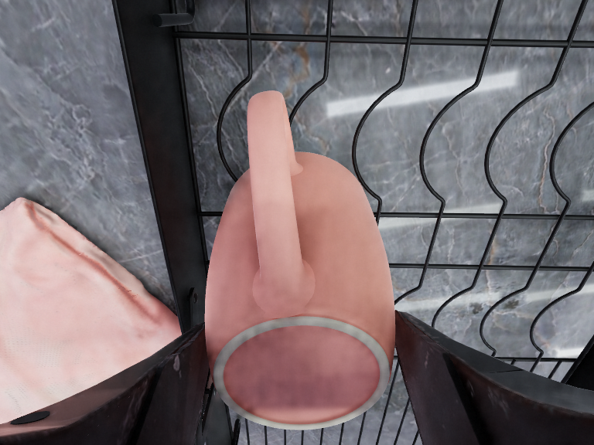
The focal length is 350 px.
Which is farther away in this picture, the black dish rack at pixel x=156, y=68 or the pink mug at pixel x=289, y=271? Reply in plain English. For the black dish rack at pixel x=156, y=68 versus the pink mug at pixel x=289, y=271, the deeper object is the black dish rack.
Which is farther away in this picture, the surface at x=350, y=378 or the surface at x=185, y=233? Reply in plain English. For the surface at x=350, y=378 versus the surface at x=185, y=233, the deeper object is the surface at x=185, y=233.
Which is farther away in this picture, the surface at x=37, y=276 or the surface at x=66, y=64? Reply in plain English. For the surface at x=37, y=276 versus the surface at x=66, y=64, the deeper object is the surface at x=37, y=276.
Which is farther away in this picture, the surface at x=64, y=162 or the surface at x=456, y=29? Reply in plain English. For the surface at x=64, y=162 versus the surface at x=456, y=29, the deeper object is the surface at x=64, y=162.
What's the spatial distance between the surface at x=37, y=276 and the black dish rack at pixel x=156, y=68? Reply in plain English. The real-world distance between the surface at x=37, y=276 and the black dish rack at pixel x=156, y=68 is approximately 17.5 cm.
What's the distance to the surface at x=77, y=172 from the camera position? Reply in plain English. From the viewpoint of this photo, the surface at x=77, y=172 is 21.6 cm away.
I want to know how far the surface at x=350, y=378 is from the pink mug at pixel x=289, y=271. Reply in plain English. Measured in 3D, the distance from the surface at x=350, y=378 to the pink mug at pixel x=289, y=271 is 4.3 cm.
